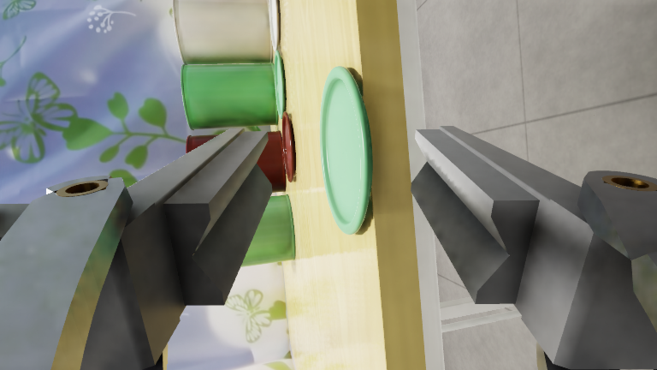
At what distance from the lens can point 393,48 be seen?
6.13 inches

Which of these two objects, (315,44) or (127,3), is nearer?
(315,44)

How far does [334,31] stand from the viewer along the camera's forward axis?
18.8 cm

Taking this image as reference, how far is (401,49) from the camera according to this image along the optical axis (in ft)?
0.623

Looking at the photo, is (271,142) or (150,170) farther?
(150,170)

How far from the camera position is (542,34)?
90.4 centimetres

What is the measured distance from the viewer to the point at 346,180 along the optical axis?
182 mm

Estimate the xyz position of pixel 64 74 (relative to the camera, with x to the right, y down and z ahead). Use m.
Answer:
(-0.496, -0.208, 0.635)

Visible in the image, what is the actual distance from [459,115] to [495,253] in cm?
133.9

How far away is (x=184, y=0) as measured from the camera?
494 mm

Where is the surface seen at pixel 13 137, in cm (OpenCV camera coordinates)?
(-58.7, -8.8, 63.0)

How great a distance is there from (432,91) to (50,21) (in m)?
1.275

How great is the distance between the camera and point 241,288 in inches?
29.39

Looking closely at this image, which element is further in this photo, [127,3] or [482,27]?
[482,27]

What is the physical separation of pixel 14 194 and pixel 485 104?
4.136 feet

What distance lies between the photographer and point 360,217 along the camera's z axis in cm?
15.4

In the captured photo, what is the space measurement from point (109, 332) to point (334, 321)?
23.4 centimetres
